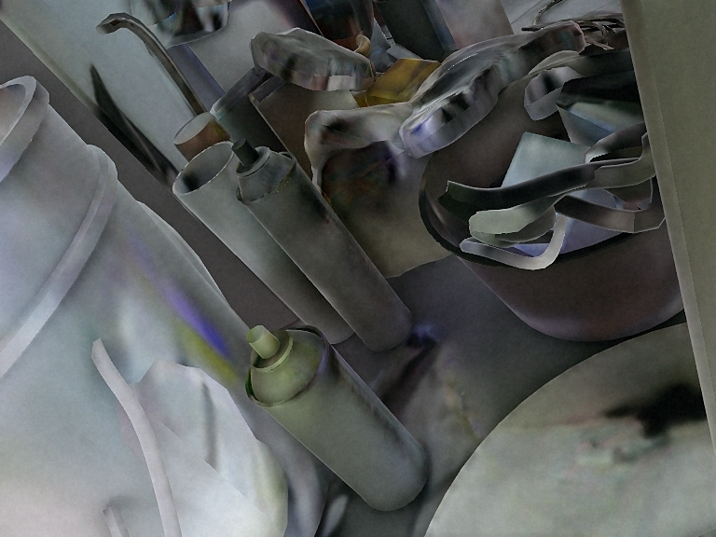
- Estimate the distance from the camera to pixel (419, 530).
- Roughly 46.3 cm from the viewpoint.
- Report the depth value at the tall spray can at pixel (327, 382).
- 39.9 cm, roughly.
- Tell me if pixel (172, 343) is farther away than pixel (137, 5). Yes or no?
- No
